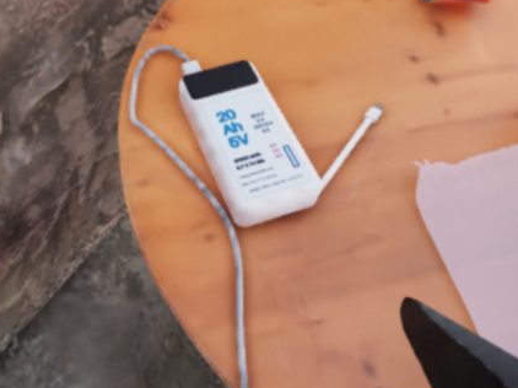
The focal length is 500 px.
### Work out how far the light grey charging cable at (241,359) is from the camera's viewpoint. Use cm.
33.3 cm

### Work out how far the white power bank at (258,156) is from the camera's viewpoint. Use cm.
39.0 cm

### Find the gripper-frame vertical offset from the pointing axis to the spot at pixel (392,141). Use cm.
down by 4.9 cm

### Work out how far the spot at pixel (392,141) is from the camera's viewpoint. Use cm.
43.3 cm

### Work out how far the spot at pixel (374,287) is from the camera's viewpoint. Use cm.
36.3 cm

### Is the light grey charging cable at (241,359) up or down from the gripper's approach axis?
down

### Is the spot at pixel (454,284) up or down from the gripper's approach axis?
down

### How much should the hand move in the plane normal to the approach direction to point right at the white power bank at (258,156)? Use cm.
right by 5.5 cm, down by 4.8 cm

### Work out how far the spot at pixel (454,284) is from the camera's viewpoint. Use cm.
36.4 cm

